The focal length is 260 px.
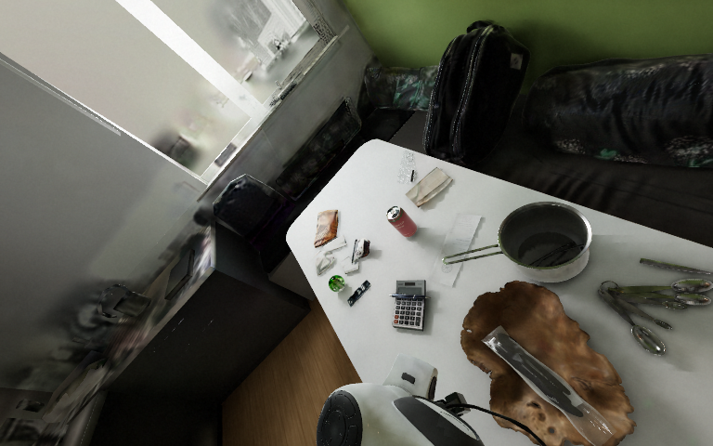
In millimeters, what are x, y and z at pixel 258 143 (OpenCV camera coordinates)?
(-733, -594, 1959)

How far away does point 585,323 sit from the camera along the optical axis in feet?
1.790

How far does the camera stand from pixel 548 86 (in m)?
0.977

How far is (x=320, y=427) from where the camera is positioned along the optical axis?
0.932 ft

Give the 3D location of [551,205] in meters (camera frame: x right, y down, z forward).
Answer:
(0.457, -0.040, 0.612)

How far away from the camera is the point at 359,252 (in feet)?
3.426

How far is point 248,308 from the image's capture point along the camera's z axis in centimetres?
180.2

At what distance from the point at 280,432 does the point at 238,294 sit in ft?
3.106

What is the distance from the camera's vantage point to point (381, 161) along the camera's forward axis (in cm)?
133.4

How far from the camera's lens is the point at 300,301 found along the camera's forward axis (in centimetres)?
208.5

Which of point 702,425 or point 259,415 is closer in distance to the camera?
point 702,425

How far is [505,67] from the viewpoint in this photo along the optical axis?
1.002 m

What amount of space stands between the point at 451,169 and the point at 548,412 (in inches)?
29.98

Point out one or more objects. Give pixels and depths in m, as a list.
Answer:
- plastic wrapped dark package (554, 386): 0.477 m
- dark bolster cushion (647, 131): 0.780 m
- silver measuring spoons (615, 301): 0.526 m
- black backpack (463, 94): 1.064 m
- bigger silver pot (525, 243): 0.698 m

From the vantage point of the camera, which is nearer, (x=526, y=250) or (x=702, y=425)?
(x=702, y=425)

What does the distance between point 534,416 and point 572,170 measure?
0.837 m

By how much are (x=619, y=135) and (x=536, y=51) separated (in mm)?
496

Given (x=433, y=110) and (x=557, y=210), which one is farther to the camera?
(x=433, y=110)
